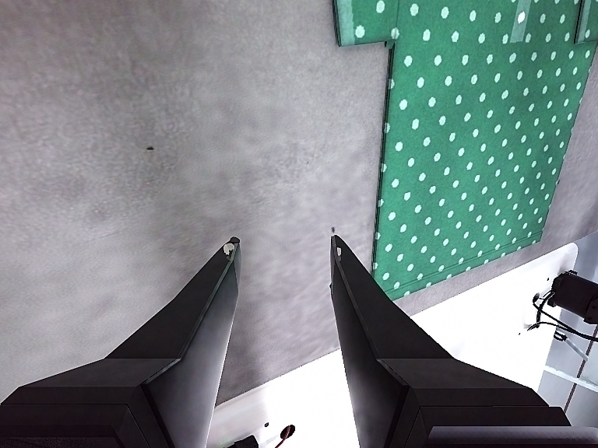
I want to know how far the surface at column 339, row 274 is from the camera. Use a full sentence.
The surface at column 339, row 274 lies at roughly 11.4 cm from the camera.
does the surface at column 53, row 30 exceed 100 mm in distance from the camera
Yes.
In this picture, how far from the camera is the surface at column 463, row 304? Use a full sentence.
The distance from the camera to the surface at column 463, row 304 is 53.0 cm.
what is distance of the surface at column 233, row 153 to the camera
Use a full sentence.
The surface at column 233, row 153 sits 28.4 cm from the camera.
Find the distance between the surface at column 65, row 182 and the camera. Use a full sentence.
In camera coordinates, the surface at column 65, row 182 has a depth of 23.4 cm.
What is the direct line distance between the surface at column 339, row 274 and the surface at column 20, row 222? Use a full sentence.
A straight line from the surface at column 339, row 274 to the surface at column 20, row 222 would be 21.3 cm long.
